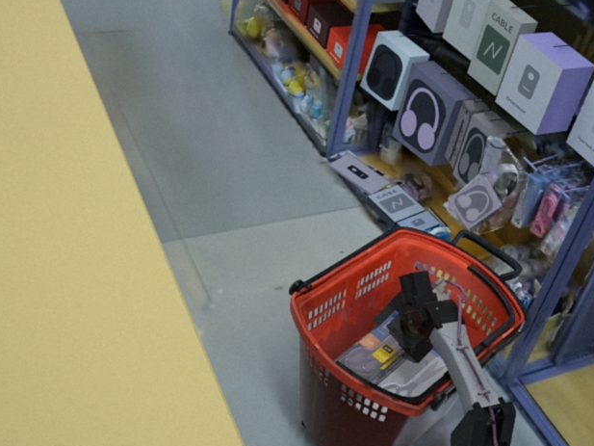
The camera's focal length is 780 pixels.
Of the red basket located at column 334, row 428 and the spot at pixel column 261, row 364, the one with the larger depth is the spot at pixel column 261, row 364.
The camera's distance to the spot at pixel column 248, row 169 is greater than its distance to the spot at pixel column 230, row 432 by 1.85 m.
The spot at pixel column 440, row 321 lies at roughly 1.55 m from the camera.
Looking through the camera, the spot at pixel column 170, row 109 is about 2.82 m away.
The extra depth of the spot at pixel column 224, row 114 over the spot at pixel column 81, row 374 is 2.05 m.
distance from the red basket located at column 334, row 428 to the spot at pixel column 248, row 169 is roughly 1.13 m
